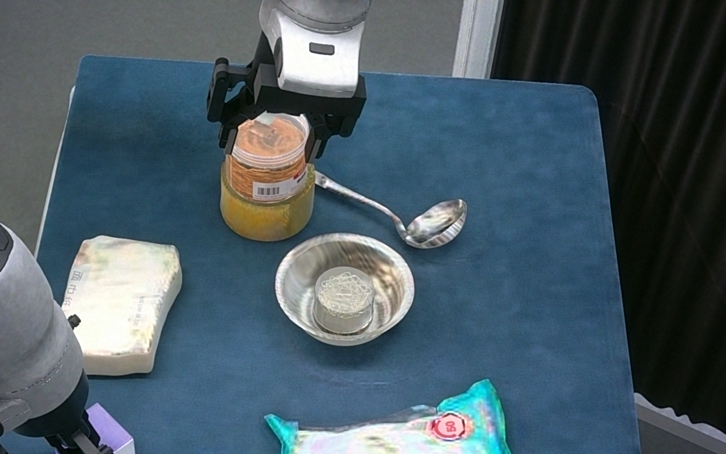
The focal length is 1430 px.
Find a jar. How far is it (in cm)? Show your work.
Position in the image: (291, 179)
Opposite edges: (226, 179), (306, 177)
Size in the image = sqrt((306 - 226)**2 + (179 - 177)**2) = 80 px
Actual size ~ 7.9 cm
Distance from the camera = focal length * actual size / size in the image = 1430 * 7.9 / 80 = 141.2 cm
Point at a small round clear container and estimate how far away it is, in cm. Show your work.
Position in the image: (346, 298)
Opposite edges: (342, 332), (346, 266)
Size in the image = sqrt((346 - 342)**2 + (332 - 266)**2) = 66 px
Actual size ~ 6.5 cm
Distance from the camera = focal length * actual size / size in the image = 1430 * 6.5 / 66 = 140.8 cm
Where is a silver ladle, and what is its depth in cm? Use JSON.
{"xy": [448, 221], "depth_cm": 148.6}
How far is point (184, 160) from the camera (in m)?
1.538
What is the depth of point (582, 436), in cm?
133.6
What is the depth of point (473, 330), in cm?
141.1
